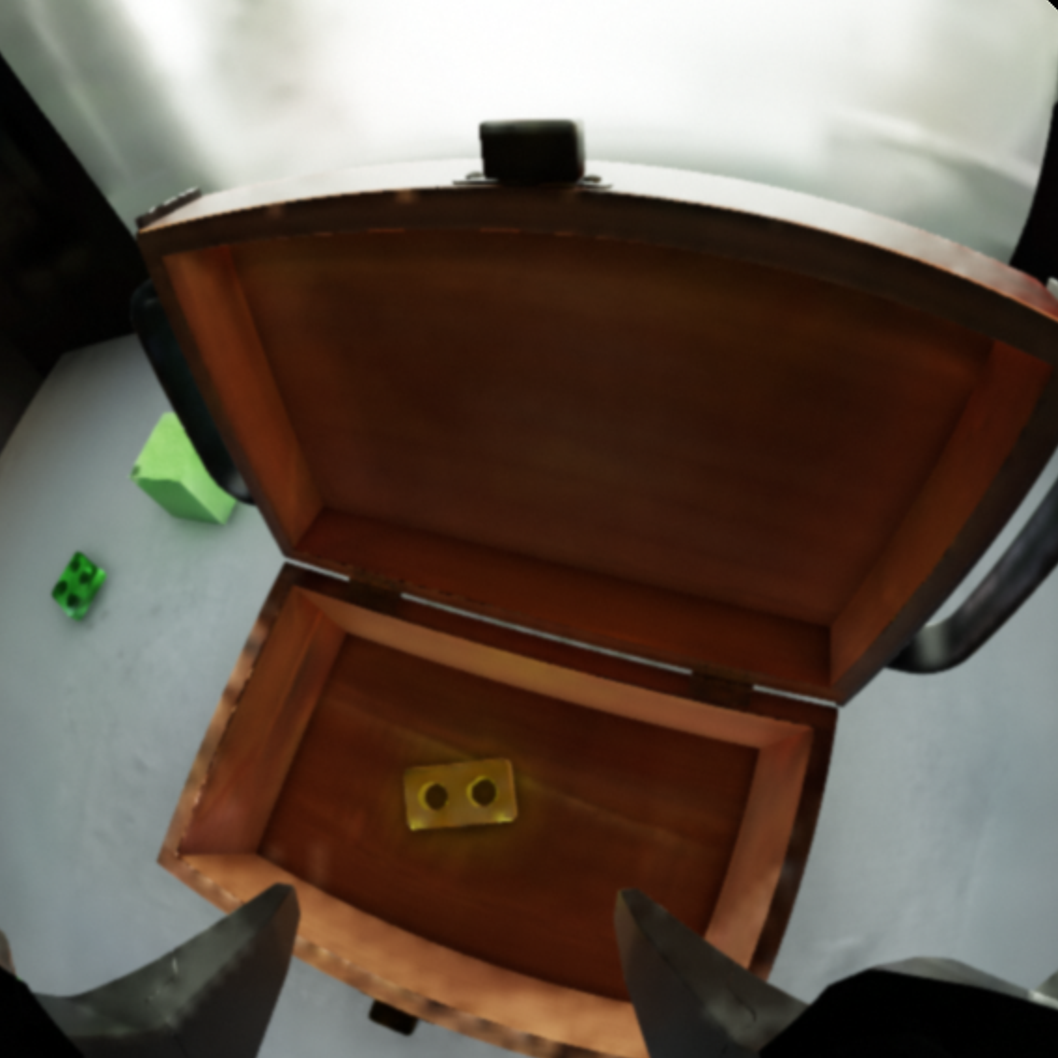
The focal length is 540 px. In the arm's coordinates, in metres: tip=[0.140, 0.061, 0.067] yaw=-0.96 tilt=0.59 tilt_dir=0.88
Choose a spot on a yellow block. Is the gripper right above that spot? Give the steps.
Yellow block: at (454, 782)
Spot straight below the gripper: (512, 862)
Error right in the picture ≈ -0.023 m
Error up in the picture ≈ 0.034 m
Picture right, in the arm's axes = (cos(yaw), sin(yaw)) = (cos(-0.96), sin(-0.96)) = (0.574, -0.819)
Picture up, in the arm's axes = (-sin(yaw), cos(yaw)) = (0.819, 0.574)
Move = error right · picture right + error up · picture up = -0.023 · (0.574, -0.819) + 0.034 · (0.819, 0.574) = (0.015, 0.038) m
Target = tip + move = (0.140, 0.061) + (0.015, 0.038) = (0.155, 0.099) m
Distance to move = √(0.015² + 0.038²) = 0.041 m
Lined up (within 0.02 m)? 0.041 ≥ 0.02, so no
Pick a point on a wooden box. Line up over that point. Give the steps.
Wooden box: at (695, 445)
Spot straight below the gripper: (512, 862)
Error right in the picture ≈ 0.064 m
Error up in the picture ≈ 0.108 m
Picture right, in the arm's axes = (cos(yaw), sin(yaw)) = (cos(-0.96), sin(-0.96)) = (0.574, -0.819)
Picture up, in the arm's axes = (-sin(yaw), cos(yaw)) = (0.819, 0.574)
Move = error right · picture right + error up · picture up = 0.064 · (0.574, -0.819) + 0.108 · (0.819, 0.574) = (0.125, 0.010) m
Target = tip + move = (0.140, 0.061) + (0.125, 0.010) = (0.265, 0.071) m
Distance to move = √(0.125² + 0.010²) = 0.125 m
Lined up already (within 0.02 m)? 0.125 ≥ 0.02, so no
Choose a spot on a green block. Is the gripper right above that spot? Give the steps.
Green block: at (88, 581)
Spot straight below the gripper: (512, 862)
Error right in the picture ≈ -0.284 m
Error up in the picture ≈ 0.143 m
Picture right, in the arm's axes = (cos(yaw), sin(yaw)) = (cos(-0.96), sin(-0.96)) = (0.574, -0.819)
Picture up, in the arm's axes = (-sin(yaw), cos(yaw)) = (0.819, 0.574)
Move = error right · picture right + error up · picture up = -0.284 · (0.574, -0.819) + 0.143 · (0.819, 0.574) = (-0.046, 0.315) m
Target = tip + move = (0.140, 0.061) + (-0.046, 0.315) = (0.094, 0.376) m
Distance to move = √((-0.046)² + 0.315²) = 0.318 m
Lined up (within 0.02 m)? 0.318 ≥ 0.02, so no
